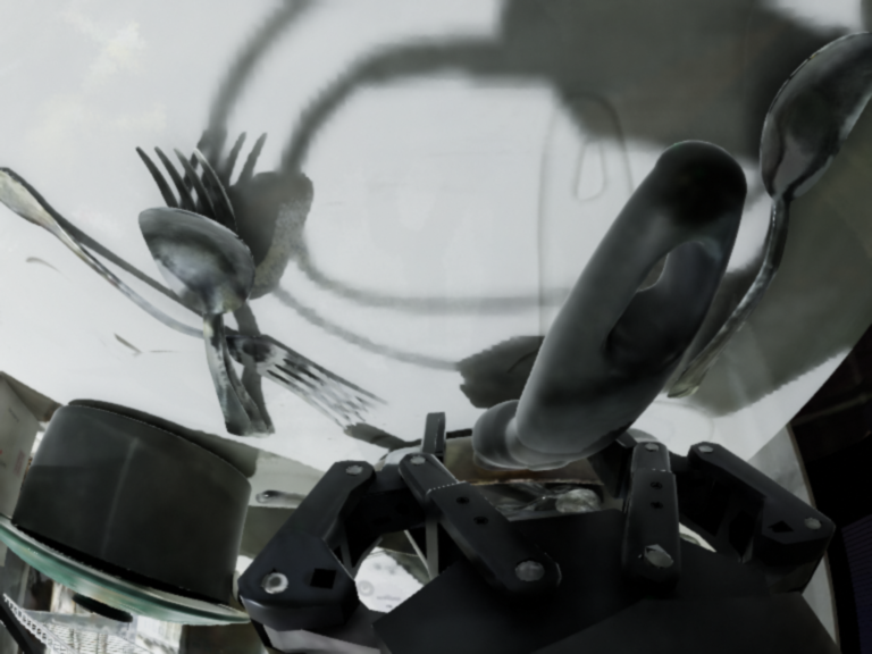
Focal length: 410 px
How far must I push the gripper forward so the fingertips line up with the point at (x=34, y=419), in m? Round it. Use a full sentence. Along the tool axis, the point at (x=34, y=419) sits beyond the tool tip by 0.07m.
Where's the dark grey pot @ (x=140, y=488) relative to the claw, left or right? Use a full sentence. Compared with the jaws, the dark grey pot @ (x=140, y=488) is off to the left.
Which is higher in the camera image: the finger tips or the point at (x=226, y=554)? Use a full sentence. The finger tips are higher in the camera image.
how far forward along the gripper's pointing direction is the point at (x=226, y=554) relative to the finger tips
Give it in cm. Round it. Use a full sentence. Counting only the direction the gripper points, the point at (x=226, y=554) is ahead of the jaw tips by 4cm.
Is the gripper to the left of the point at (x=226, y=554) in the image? no
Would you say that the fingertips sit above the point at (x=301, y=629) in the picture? Yes.
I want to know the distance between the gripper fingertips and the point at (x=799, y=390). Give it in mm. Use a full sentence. The gap between the jaw tips and the point at (x=799, y=390) is about 201mm.
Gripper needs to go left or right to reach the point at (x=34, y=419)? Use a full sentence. The point at (x=34, y=419) is positioned to the gripper's left.
